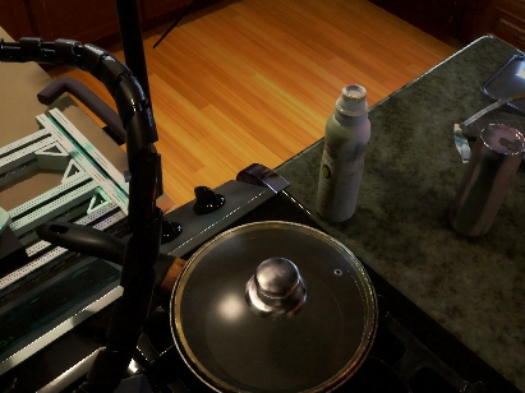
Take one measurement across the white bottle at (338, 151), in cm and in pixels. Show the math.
Actual span ≈ 4.8 cm
Edges: (324, 150), (364, 155)
Span in the image = sqrt((364 - 324)^2 + (155 - 150)^2) = 40 px
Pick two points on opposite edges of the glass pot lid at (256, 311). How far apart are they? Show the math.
Actual span ≈ 18.9 cm
Edges: (174, 311), (373, 311)
Span in the image = 373 - 174 = 199 px
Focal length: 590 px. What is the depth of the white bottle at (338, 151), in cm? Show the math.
Distance = focal length * actual span / span in the image = 590 * 4.8 / 40 = 70.8 cm
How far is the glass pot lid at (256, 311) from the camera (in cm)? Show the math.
Distance = focal length * actual span / span in the image = 590 * 18.9 / 199 = 56.0 cm
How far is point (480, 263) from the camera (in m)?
0.738
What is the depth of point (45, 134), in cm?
93.3
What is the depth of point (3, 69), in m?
1.098
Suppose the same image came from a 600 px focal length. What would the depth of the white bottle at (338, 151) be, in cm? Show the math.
Distance = focal length * actual span / span in the image = 600 * 4.8 / 40 = 72.0 cm
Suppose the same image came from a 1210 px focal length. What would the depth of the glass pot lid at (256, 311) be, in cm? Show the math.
Distance = focal length * actual span / span in the image = 1210 * 18.9 / 199 = 114.9 cm
